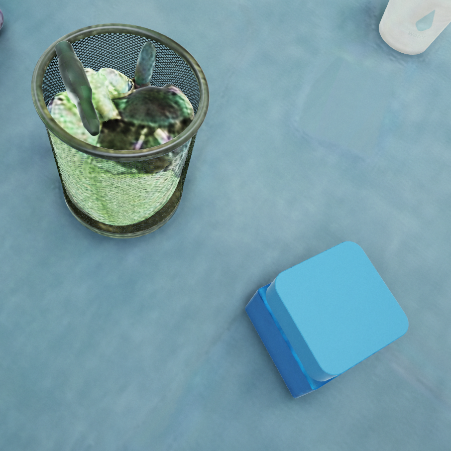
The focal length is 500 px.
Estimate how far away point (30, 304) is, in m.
0.29
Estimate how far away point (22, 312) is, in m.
0.29
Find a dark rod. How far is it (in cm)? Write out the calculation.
Pixel: (83, 95)
Edges: (67, 92), (90, 84)
Size in pixels = √((90 − 67)² + (92 − 84)²) = 24 px
Actual size ≈ 1.2 cm
Distance from the camera = focal length × actual size ÷ size in pixels = 500 × 1.2 ÷ 24 = 25.0 cm
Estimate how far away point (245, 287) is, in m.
0.33
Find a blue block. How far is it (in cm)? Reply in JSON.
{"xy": [321, 306], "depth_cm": 26.6}
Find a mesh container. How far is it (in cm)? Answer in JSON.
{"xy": [199, 75], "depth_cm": 26.9}
